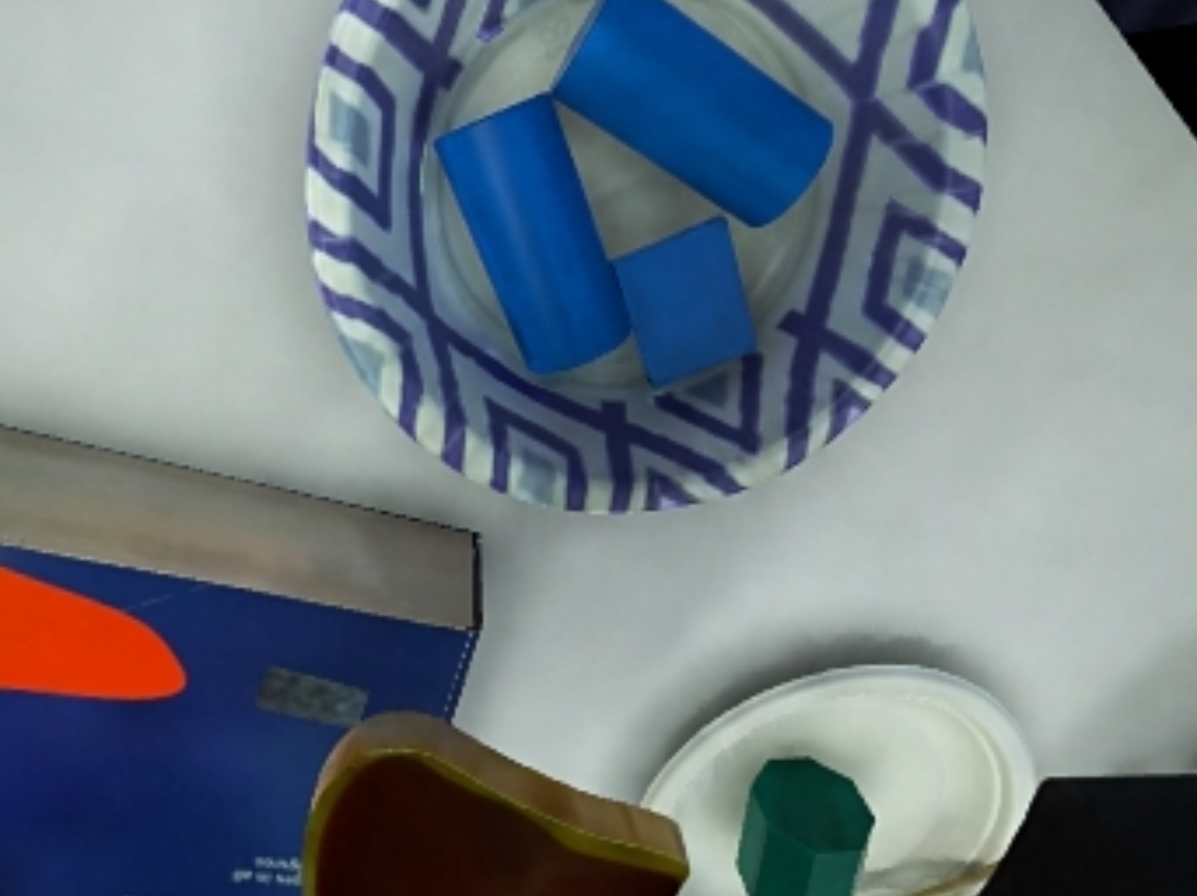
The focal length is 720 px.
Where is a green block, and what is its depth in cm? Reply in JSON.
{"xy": [789, 824], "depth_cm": 23.7}
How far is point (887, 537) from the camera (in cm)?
23.6
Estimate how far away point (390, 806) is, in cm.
11.9
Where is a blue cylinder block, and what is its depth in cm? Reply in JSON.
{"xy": [670, 92], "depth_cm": 15.2}
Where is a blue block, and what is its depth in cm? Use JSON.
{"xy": [526, 173], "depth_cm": 15.5}
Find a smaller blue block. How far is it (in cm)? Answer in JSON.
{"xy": [691, 281], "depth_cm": 17.6}
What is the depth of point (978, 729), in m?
0.25
